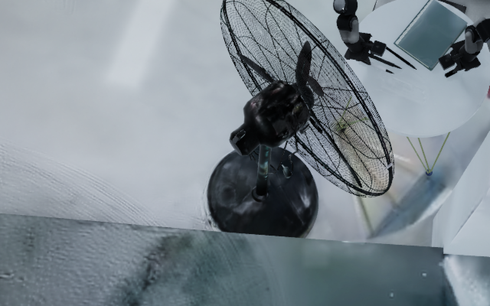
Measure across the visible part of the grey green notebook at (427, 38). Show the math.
True span ≈ 21.9 cm
Endpoints: (412, 57), (450, 10)
Span in the image = sqrt((450 - 412)^2 + (57 - 10)^2) = 60 px
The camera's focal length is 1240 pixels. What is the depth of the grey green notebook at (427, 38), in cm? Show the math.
Distance = focal length * true span / span in the image = 1240 * 21.9 / 60 = 452.6 cm
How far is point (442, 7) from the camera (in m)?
4.280
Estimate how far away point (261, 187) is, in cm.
458.9
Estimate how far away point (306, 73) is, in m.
3.645
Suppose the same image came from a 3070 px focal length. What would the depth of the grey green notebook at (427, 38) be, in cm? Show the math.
Distance = focal length * true span / span in the image = 3070 * 21.9 / 60 = 1120.5 cm
